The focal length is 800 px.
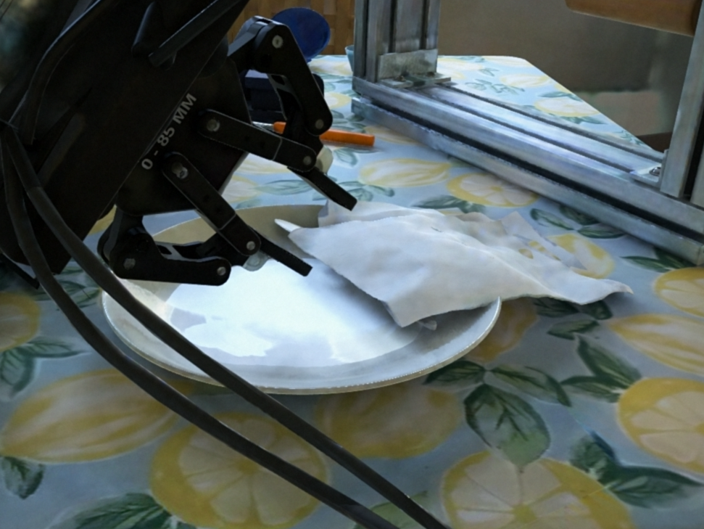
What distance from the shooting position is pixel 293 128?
39.5cm

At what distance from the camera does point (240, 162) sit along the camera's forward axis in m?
0.377

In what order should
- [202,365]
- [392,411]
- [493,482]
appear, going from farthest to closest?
1. [392,411]
2. [493,482]
3. [202,365]

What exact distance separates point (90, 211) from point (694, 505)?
27.0 centimetres

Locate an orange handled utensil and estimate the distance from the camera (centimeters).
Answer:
[328,136], 76.1 centimeters

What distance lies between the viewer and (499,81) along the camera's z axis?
39.86 inches

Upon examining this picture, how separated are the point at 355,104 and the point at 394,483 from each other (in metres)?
0.565

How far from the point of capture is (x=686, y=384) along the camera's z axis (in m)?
0.420

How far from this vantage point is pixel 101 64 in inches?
9.75

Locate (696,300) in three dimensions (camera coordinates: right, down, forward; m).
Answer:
(0.215, 0.023, 0.503)

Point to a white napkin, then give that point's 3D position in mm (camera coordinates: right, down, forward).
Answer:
[387,247], at (21, -10, 471)

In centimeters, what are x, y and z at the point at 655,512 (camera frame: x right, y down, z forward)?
(12.6, 10.3, 33.4)

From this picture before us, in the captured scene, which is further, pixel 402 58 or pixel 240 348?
pixel 402 58

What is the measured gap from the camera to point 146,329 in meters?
0.412

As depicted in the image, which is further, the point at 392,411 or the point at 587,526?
the point at 392,411

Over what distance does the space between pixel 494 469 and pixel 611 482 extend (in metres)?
0.051

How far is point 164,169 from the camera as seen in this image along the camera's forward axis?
350 mm

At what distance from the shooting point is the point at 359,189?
658 millimetres

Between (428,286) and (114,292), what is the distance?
0.774ft
